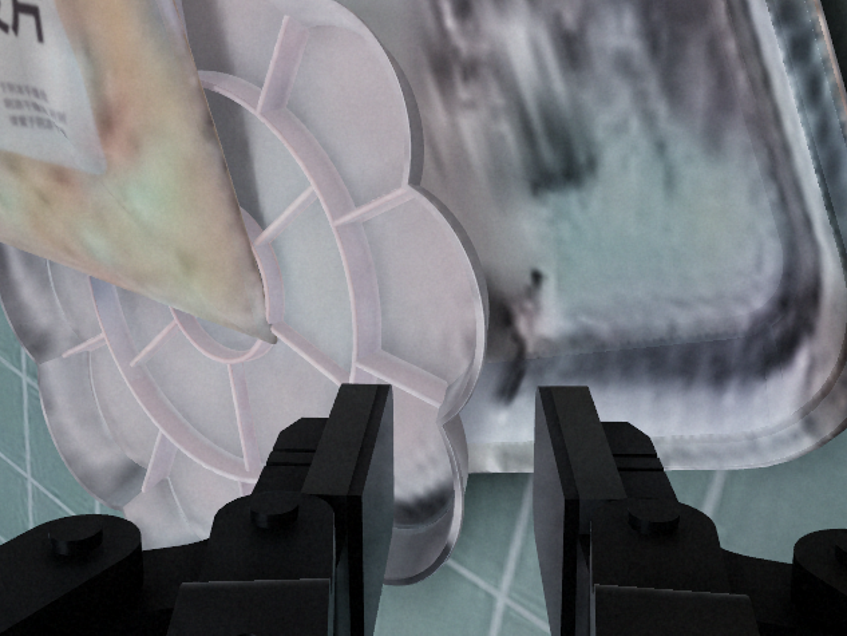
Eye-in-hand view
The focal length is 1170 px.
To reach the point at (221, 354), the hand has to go left.
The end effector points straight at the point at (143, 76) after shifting seven centimetres to the left and four centimetres up.
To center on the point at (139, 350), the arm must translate left.
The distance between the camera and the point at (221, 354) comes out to twenty-nine centimetres.
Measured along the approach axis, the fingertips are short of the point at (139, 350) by sixteen centimetres.
